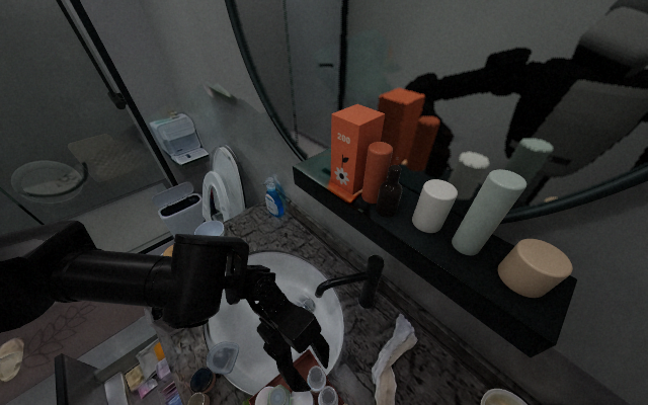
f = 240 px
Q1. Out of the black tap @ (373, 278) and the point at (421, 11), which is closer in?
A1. The point at (421, 11), by the look of it.

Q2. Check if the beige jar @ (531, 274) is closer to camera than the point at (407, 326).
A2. yep

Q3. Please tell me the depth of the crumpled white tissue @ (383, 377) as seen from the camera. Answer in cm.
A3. Maybe 55.0 cm.

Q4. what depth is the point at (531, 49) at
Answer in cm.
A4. Close to 23.7 cm.

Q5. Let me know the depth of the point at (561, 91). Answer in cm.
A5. Depth: 23.5 cm.

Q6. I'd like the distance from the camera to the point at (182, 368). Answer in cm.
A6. Approximately 57.8 cm.

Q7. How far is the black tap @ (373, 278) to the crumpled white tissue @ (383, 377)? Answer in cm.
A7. Estimated: 22.1 cm.

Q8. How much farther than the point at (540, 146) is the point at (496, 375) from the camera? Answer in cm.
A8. by 23.8 cm

